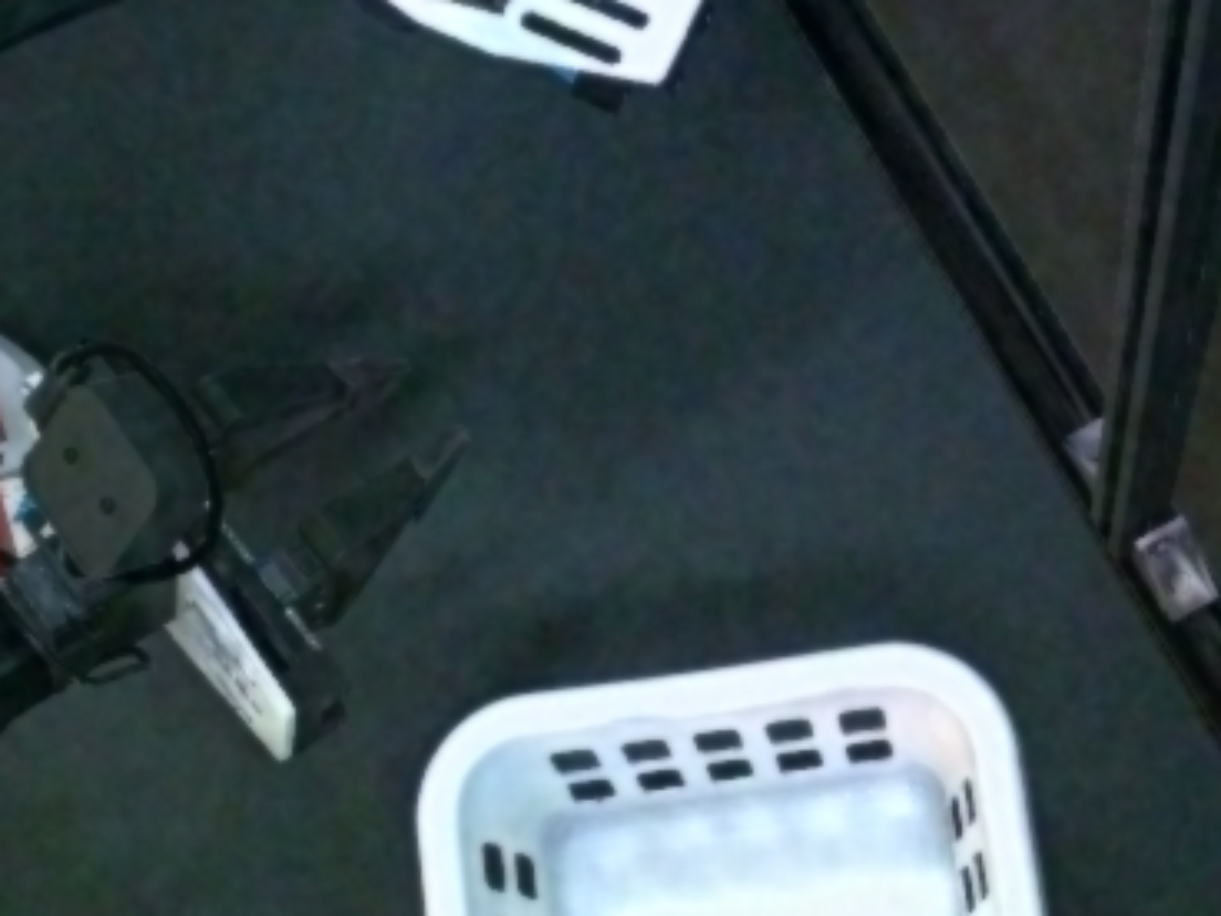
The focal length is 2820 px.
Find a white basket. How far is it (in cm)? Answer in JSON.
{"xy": [635, 907], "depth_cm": 102.2}
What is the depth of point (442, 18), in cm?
97.4
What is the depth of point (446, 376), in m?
1.101
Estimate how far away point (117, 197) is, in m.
1.141
